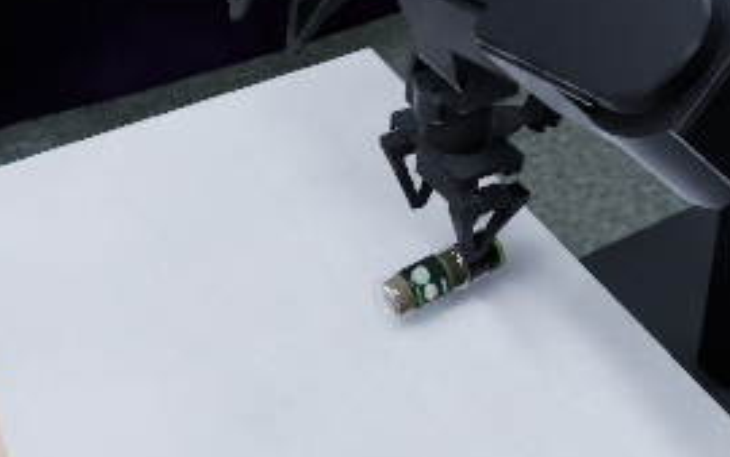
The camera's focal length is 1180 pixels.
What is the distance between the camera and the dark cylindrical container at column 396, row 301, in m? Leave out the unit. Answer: 0.979
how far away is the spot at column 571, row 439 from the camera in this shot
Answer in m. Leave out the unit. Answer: 0.898
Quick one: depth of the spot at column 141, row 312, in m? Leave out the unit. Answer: 1.039
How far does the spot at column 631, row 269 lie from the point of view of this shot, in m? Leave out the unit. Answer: 1.548
